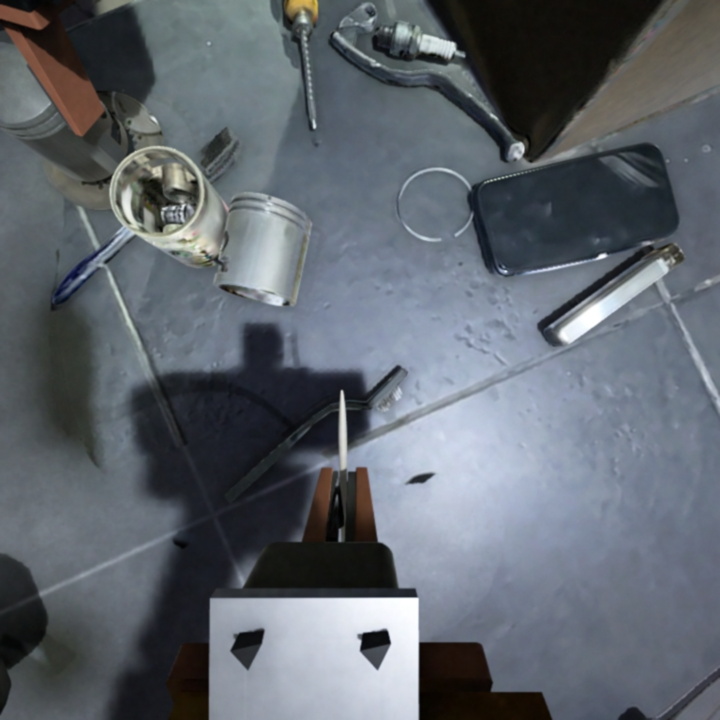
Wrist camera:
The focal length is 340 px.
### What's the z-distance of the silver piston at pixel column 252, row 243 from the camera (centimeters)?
21.7 cm, roughly.

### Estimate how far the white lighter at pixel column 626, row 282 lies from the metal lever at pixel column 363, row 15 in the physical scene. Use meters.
Around 0.294 m, point to point.

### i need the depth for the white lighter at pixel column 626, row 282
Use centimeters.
About 25.7 cm from the camera.

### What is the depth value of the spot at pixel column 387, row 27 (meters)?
Roughly 0.265 m from the viewpoint.

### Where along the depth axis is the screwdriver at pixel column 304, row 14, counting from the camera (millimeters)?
It's roughly 263 mm from the lens.

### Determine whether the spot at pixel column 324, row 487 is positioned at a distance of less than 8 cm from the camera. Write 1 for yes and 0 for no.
0

